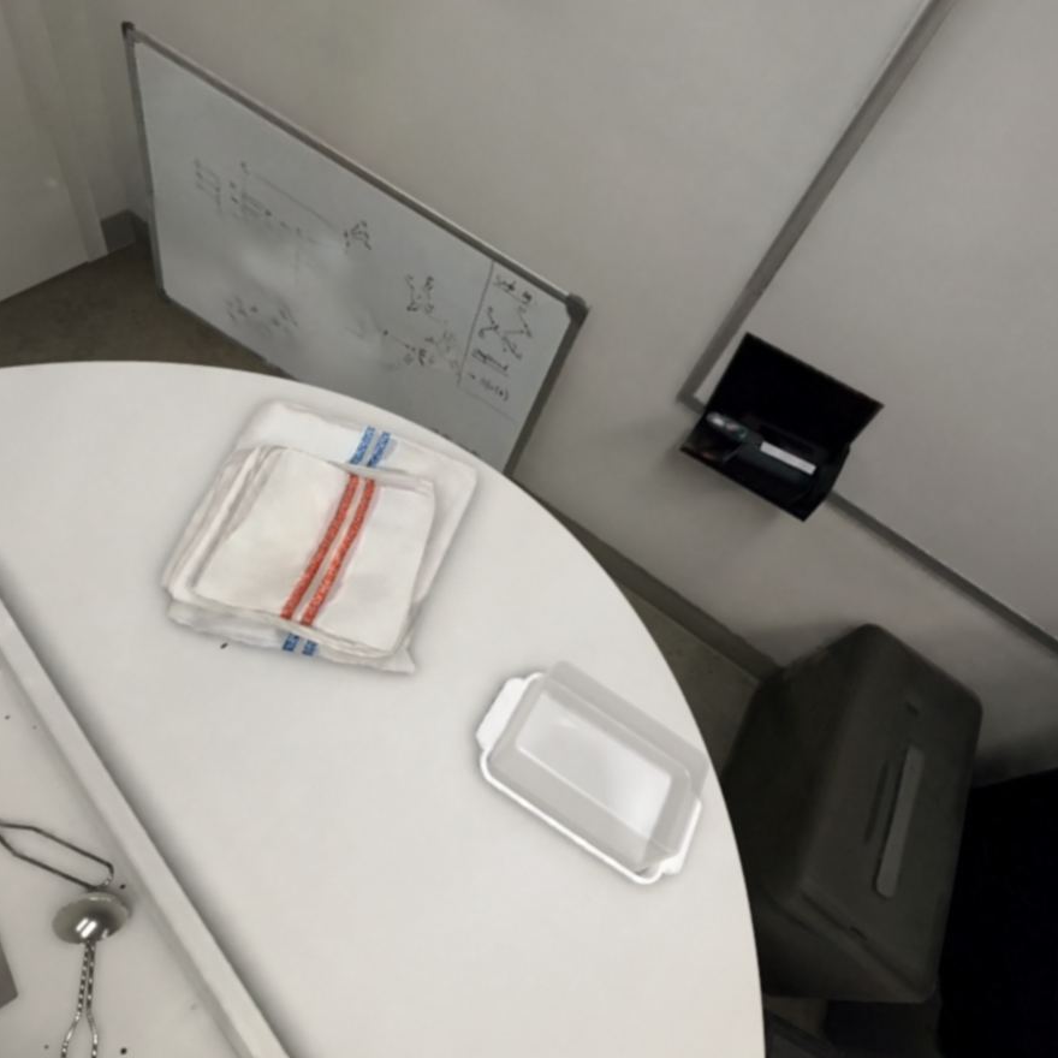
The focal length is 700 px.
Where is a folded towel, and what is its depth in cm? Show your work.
Position in the image: (354, 558)
Opposite edges: (203, 518), (417, 573)
Size in pixels = √((417 − 203)² + (573 − 518)²) = 221 px
Actual size ≈ 17.3 cm
Distance = focal length × actual size / size in pixels = 700 × 17.3 / 221 = 54.8 cm
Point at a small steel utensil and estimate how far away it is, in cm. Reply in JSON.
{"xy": [78, 919], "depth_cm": 41.1}
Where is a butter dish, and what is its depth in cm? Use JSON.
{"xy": [505, 700], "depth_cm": 54.7}
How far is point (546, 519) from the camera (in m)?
0.68
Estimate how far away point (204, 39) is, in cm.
114.9
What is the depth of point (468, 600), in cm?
60.5
